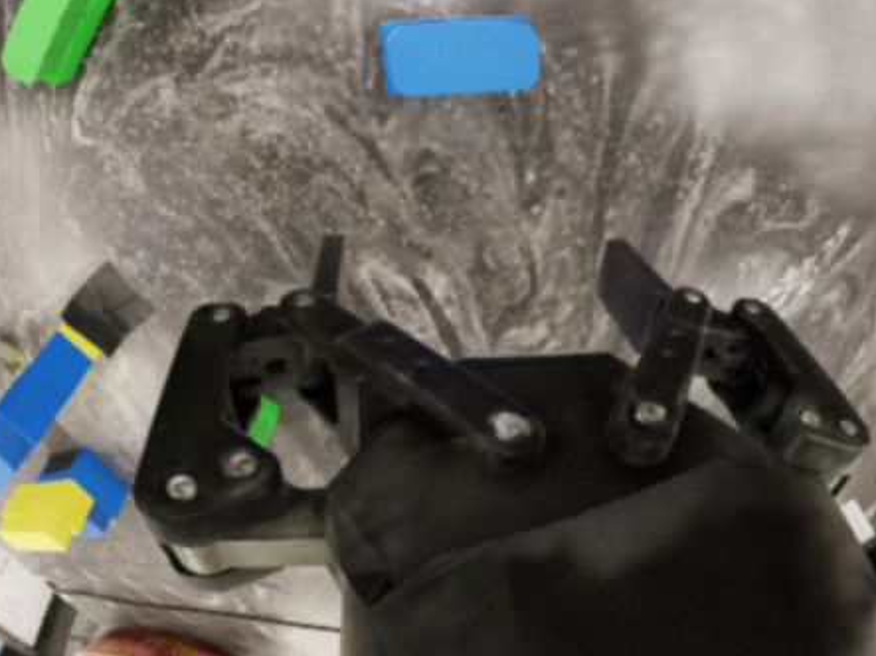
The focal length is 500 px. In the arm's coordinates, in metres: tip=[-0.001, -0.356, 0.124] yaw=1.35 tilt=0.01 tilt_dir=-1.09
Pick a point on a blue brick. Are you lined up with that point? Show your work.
Blue brick: pixel (103, 483)
Spot straight below the gripper: (442, 162)
Gap right in the picture ≈ -0.286 m
Gap up in the picture ≈ -0.278 m
Picture right, in the arm's axes = (cos(yaw), sin(yaw)) = (cos(1.35), sin(1.35)) = (0.219, 0.976)
Picture up, in the arm's axes = (-sin(yaw), cos(yaw)) = (-0.976, 0.219)
Move = gap right × picture right + gap up × picture up = -0.286 × (0.219, 0.976) + (-0.278) × (-0.976, 0.219) = (0.209, -0.340) m
New position = tip + move = (-0.001, -0.356) + (0.209, -0.340) = (0.208, -0.696) m
Distance to move = √(0.209² + (-0.340)²) = 0.399 m
Lined up (within 0.02 m)? 0.399 ≥ 0.02, so no
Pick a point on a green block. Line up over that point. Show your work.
Green block: pixel (64, 30)
Spot straight below the gripper: (442, 162)
Gap right in the picture ≈ -0.189 m
Gap up in the picture ≈ 0.085 m
Picture right, in the arm's axes = (cos(yaw), sin(yaw)) = (cos(1.35), sin(1.35)) = (0.219, 0.976)
Picture up, in the arm's axes = (-sin(yaw), cos(yaw)) = (-0.976, 0.219)
Move = gap right × picture right + gap up × picture up = -0.189 × (0.219, 0.976) + 0.085 × (-0.976, 0.219) = (-0.124, -0.166) m
New position = tip + move = (-0.001, -0.356) + (-0.124, -0.166) = (-0.125, -0.522) m
Distance to move = √((-0.124)² + (-0.166)²) = 0.207 m
Already lined up (within 0.02 m)? 0.207 ≥ 0.02, so no
